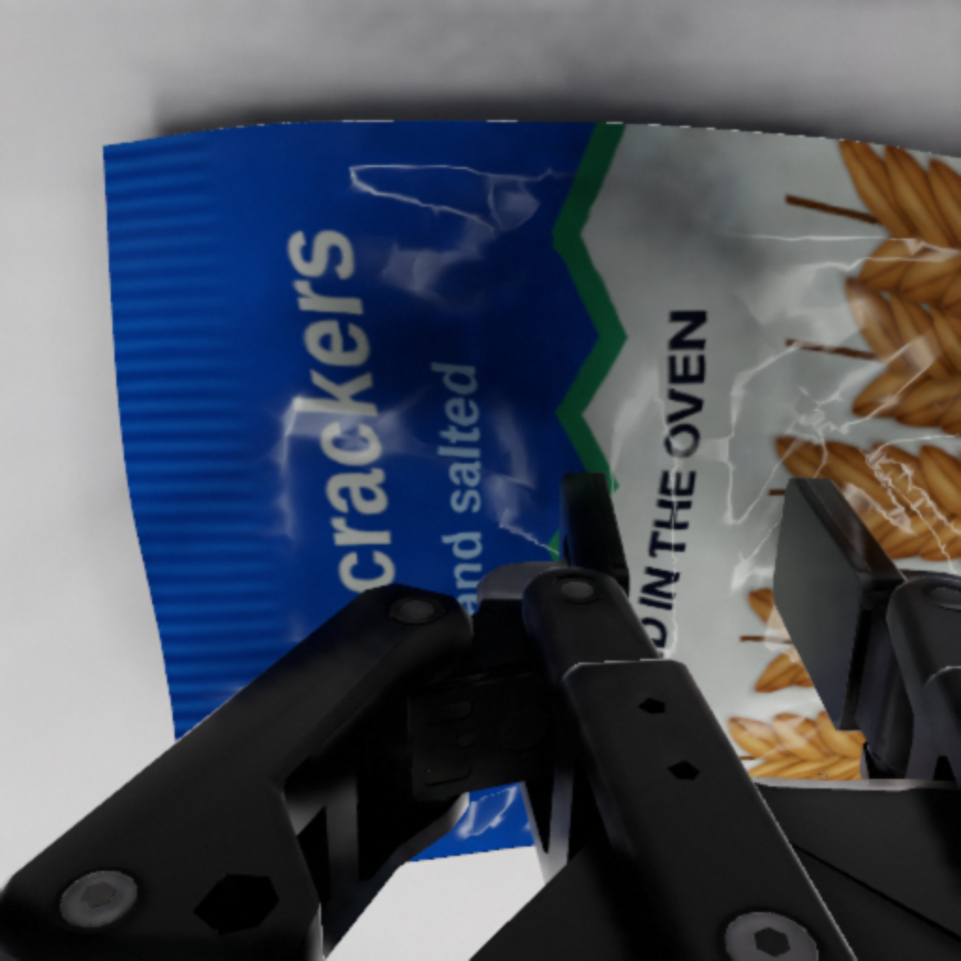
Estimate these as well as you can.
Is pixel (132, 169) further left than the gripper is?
yes
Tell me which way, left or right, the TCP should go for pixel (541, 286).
left
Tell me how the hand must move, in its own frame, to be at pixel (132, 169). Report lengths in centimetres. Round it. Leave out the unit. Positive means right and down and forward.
(-9, -5, 2)
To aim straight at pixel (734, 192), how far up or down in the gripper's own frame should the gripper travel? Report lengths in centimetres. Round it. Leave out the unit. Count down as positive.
-5
